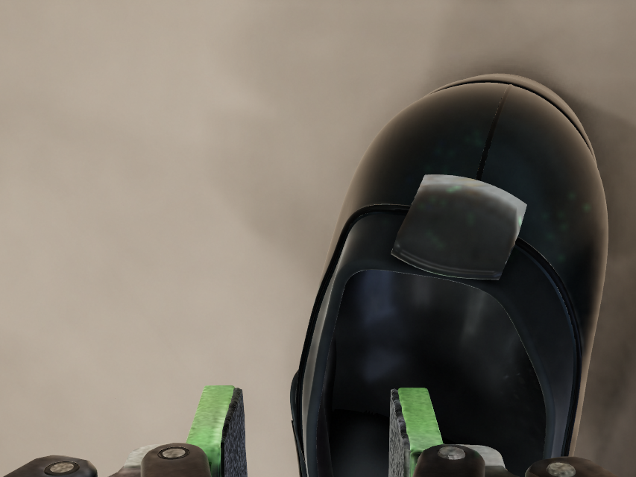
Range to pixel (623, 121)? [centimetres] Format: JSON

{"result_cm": 24.7}

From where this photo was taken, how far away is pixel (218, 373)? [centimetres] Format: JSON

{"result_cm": 32.9}

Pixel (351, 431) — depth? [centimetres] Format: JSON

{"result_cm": 29.7}

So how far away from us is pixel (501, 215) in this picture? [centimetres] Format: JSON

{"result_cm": 17.4}

